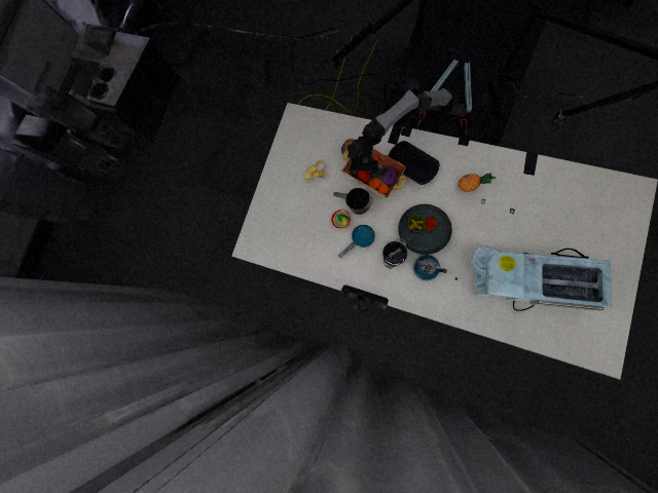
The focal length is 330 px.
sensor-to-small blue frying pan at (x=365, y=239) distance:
1.66 metres
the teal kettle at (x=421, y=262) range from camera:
1.49 metres
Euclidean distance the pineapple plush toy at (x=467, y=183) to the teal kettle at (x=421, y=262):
0.45 metres
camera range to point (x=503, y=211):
1.60 metres
